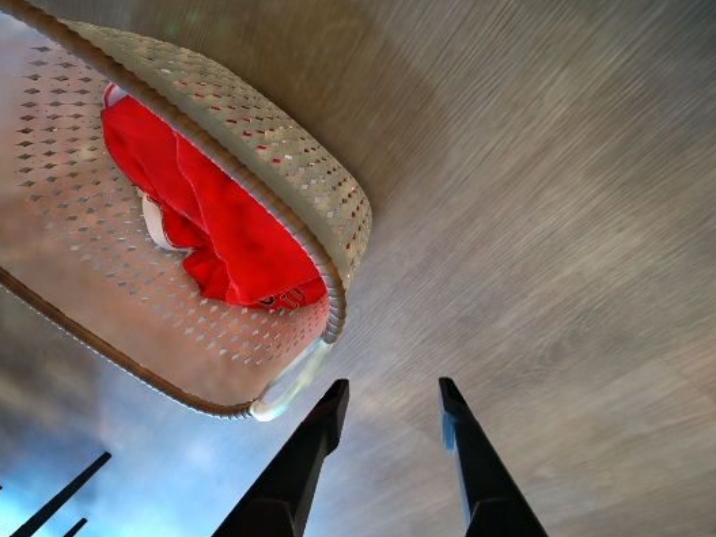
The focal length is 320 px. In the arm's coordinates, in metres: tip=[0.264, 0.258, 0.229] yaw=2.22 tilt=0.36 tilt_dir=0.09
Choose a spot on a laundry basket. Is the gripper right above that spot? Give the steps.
Laundry basket: pixel (2, 40)
Going straight down, the gripper lands at: (438, 219)
Error right in the picture ≈ -0.262 m
Error up in the picture ≈ 0.148 m
Picture right, in the arm's axes = (cos(yaw), sin(yaw)) = (cos(2.22), sin(2.22)) = (-0.605, 0.797)
Picture up, in the arm's axes = (-sin(yaw), cos(yaw)) = (-0.797, -0.605)
Move = error right × picture right + error up × picture up = -0.262 × (-0.605, 0.797) + 0.148 × (-0.797, -0.605) = (0.041, -0.298) m
Goal = tip + move = (0.264, 0.258) + (0.041, -0.298) = (0.305, -0.040) m
Length of the move = √(0.041² + (-0.298)²) = 0.301 m
Lined up (within 0.02 m)? 0.301 ≥ 0.02, so no
